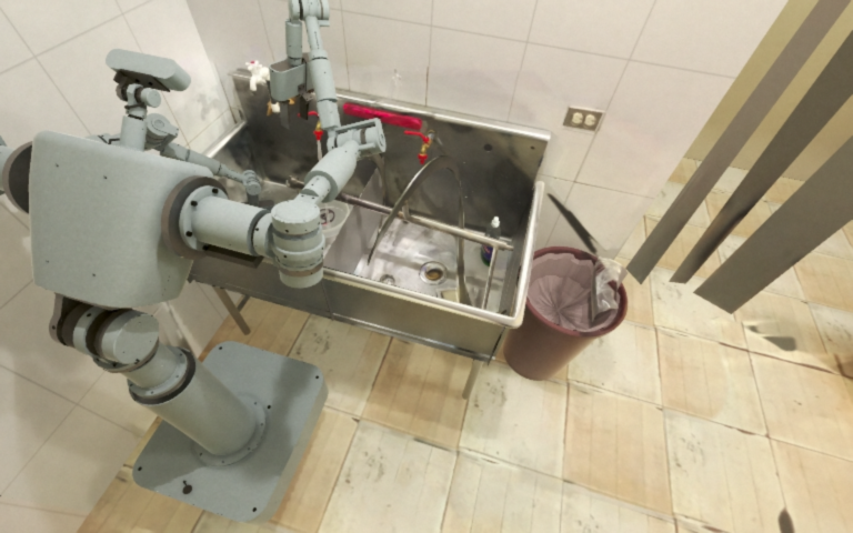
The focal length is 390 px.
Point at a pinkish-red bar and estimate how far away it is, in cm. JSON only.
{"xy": [397, 119], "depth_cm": 145.3}
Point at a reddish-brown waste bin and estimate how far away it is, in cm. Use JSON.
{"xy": [524, 353], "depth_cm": 178.8}
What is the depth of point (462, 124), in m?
1.416
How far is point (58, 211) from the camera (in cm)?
71.1
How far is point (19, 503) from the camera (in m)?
1.251
